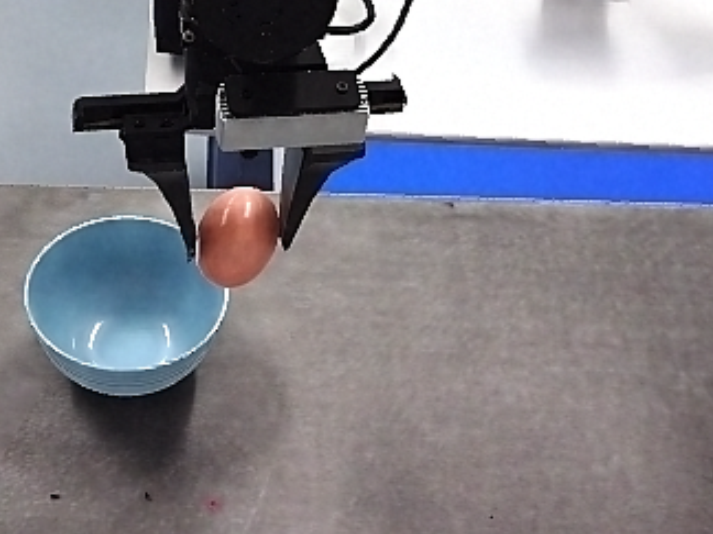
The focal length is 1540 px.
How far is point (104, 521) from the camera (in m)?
0.855
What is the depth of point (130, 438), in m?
0.893
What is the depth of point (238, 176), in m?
1.907
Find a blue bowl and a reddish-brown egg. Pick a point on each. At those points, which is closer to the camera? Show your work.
Blue bowl: pixel (135, 277), depth ≈ 95.0 cm
Reddish-brown egg: pixel (225, 238), depth ≈ 80.3 cm
Compare the depths: 80.3 < 95.0
Answer: reddish-brown egg
